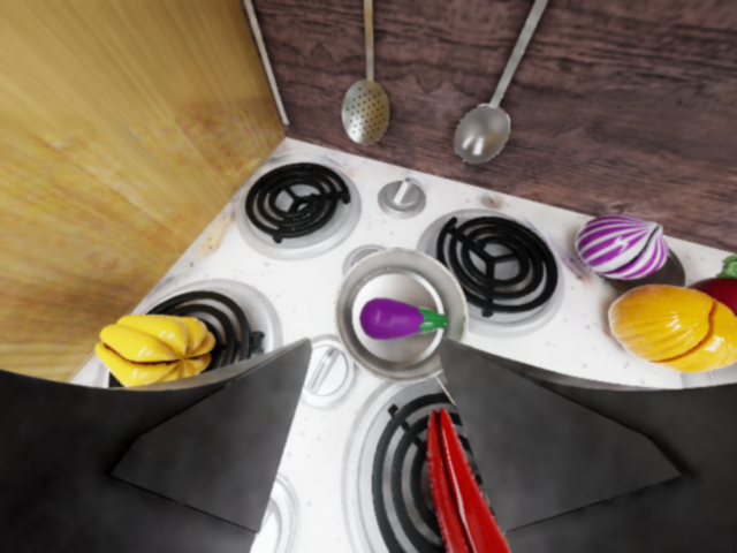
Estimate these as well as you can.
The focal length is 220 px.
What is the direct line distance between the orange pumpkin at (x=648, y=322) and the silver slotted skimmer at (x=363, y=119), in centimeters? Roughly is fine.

30

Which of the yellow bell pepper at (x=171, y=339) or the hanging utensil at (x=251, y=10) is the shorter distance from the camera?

yellow bell pepper

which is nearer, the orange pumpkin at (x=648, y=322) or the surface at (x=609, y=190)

orange pumpkin at (x=648, y=322)

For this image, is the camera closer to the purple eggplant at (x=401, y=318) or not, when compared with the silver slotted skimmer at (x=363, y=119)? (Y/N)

Y

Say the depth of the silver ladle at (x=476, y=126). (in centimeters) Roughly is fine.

21

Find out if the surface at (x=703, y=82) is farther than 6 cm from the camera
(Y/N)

Y

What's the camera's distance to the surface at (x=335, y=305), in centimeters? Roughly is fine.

16

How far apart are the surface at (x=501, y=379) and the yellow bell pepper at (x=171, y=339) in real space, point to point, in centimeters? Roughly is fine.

17

